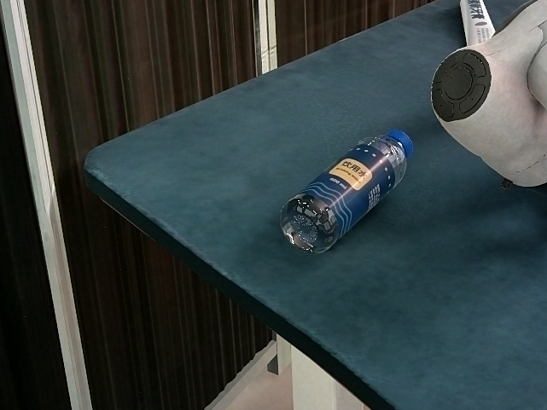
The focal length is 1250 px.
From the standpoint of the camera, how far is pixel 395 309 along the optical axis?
1.319 meters

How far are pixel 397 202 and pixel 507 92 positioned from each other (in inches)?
13.12

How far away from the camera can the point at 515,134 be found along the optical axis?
1204mm

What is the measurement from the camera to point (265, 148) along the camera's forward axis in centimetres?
159.4

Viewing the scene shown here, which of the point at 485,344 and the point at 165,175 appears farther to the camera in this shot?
the point at 165,175

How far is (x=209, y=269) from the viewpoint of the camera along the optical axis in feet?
4.611

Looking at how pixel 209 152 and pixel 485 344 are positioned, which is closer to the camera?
pixel 485 344

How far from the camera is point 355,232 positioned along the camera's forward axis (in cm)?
143.6

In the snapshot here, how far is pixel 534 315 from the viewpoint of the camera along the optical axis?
130.1cm

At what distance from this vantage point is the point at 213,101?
170.0 centimetres

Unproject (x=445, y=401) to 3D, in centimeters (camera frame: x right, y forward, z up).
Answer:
(16.5, 120.2, -18.9)

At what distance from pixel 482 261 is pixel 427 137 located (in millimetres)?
266

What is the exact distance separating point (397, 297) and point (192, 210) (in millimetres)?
289

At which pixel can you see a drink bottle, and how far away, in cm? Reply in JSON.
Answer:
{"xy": [340, 202], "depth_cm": 138.2}

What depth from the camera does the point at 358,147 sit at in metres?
1.457

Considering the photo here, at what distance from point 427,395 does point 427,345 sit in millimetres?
74

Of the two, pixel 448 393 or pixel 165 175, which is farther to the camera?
pixel 165 175

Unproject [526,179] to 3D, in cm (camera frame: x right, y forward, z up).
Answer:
(25.9, 128.2, 2.6)
